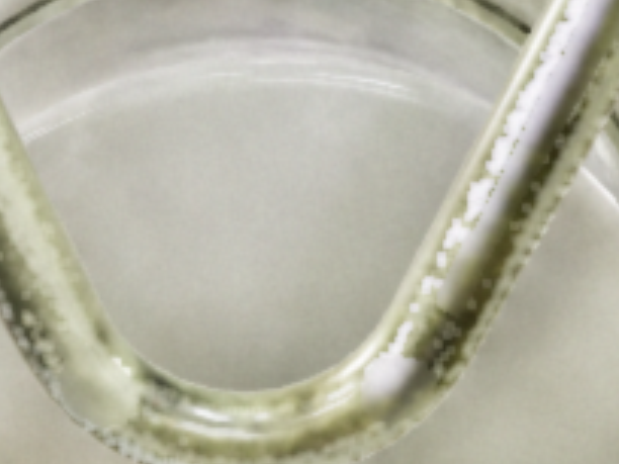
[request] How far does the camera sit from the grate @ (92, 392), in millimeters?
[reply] About 89 millimeters.
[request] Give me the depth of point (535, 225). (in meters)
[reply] About 0.086 meters.
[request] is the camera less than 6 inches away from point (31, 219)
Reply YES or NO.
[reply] YES.
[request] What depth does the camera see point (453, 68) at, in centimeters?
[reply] About 12.1 centimeters.
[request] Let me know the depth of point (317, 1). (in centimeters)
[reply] About 12.3 centimeters.
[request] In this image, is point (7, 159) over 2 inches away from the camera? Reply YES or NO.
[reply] YES.
